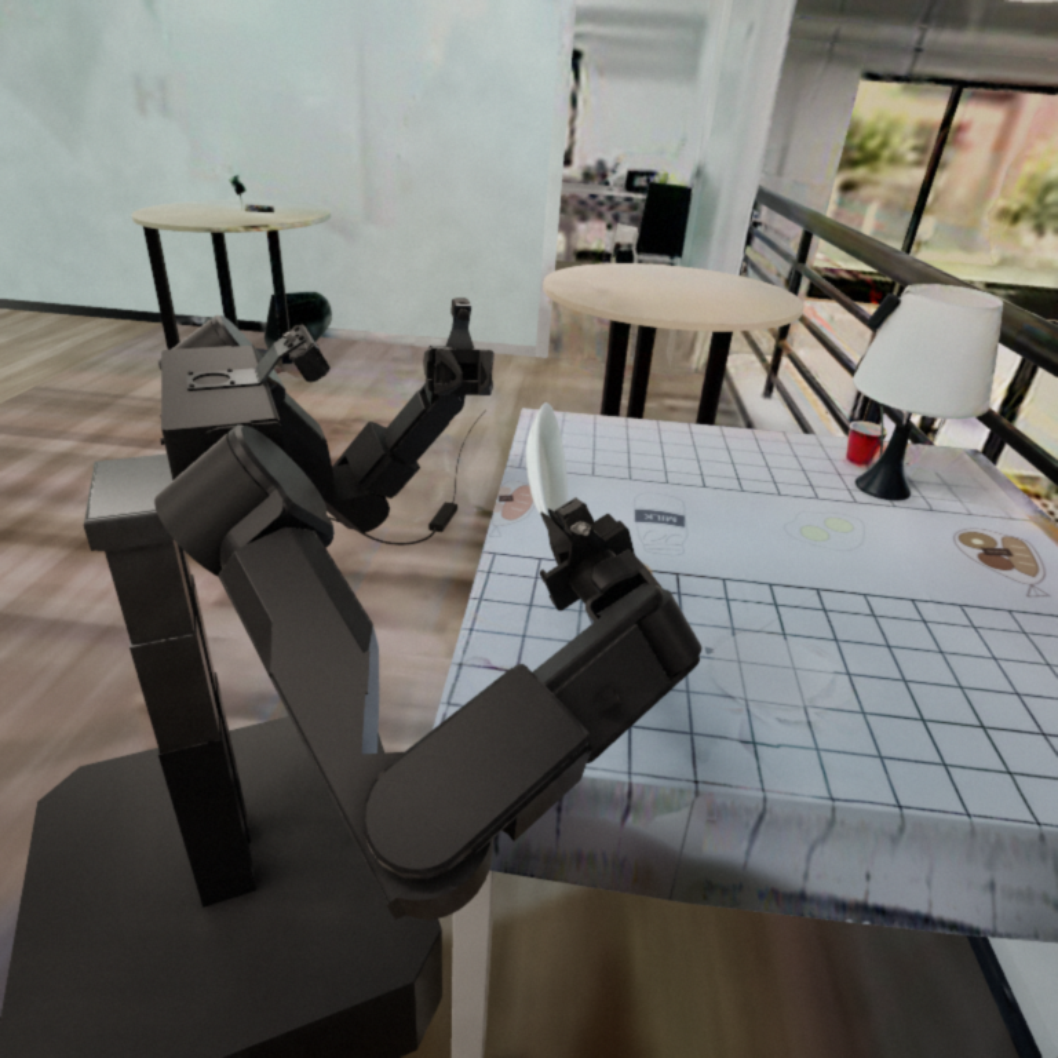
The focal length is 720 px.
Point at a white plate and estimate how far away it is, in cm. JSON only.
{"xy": [550, 475], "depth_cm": 91.2}
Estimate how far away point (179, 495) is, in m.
0.658
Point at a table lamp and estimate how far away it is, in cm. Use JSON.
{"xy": [936, 324], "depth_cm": 115.5}
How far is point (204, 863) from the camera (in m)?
1.104
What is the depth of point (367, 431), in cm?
127.0
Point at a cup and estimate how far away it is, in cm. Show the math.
Pixel: (863, 455)
Edges: (860, 466), (866, 421)
Span in the image = sqrt((866 - 860)^2 + (466 - 421)^2) = 45 px
Actual span: about 9.7 cm
Depth = focal length * actual span / span in the image = 720 * 9.7 / 45 = 155.2 cm
